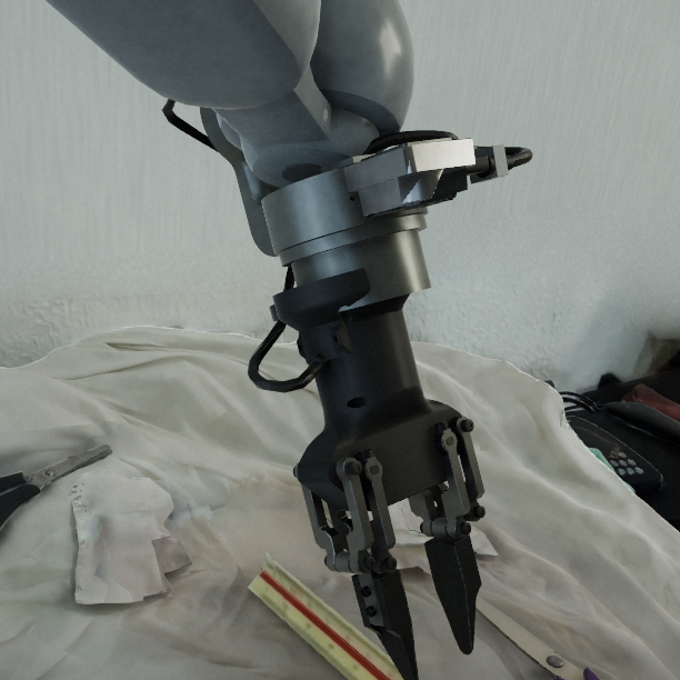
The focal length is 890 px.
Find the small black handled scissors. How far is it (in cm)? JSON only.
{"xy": [1, 496], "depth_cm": 58.0}
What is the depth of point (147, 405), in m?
0.682
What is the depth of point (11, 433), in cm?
61.8
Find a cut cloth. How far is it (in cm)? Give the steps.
Position in the image: (129, 558)
Opposite edges: (77, 560), (156, 560)
Apparent size = 156 - 77 = 79 px
Actual size ~ 4.8 cm
Depth = focal length * actual size / apparent size = 890 * 4.8 / 79 = 54.1 cm
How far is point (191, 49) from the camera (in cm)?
30.7
